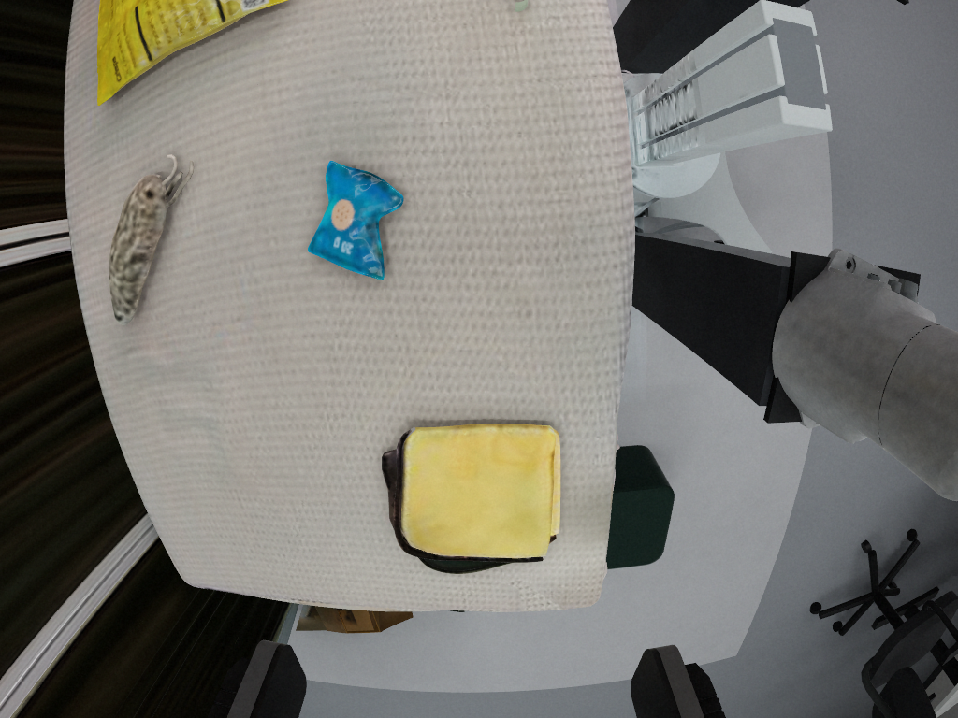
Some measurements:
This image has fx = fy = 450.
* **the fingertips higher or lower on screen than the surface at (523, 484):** Lower
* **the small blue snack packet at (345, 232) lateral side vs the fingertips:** Left
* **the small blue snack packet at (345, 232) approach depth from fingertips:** 28cm
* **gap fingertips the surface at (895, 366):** 33cm
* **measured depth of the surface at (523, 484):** 39cm
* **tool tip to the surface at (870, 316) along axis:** 19cm
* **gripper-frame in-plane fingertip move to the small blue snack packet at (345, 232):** Left by 10cm; up by 9cm
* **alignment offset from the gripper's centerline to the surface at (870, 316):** Right by 32cm; up by 5cm
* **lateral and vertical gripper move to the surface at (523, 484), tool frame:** Right by 4cm; down by 13cm
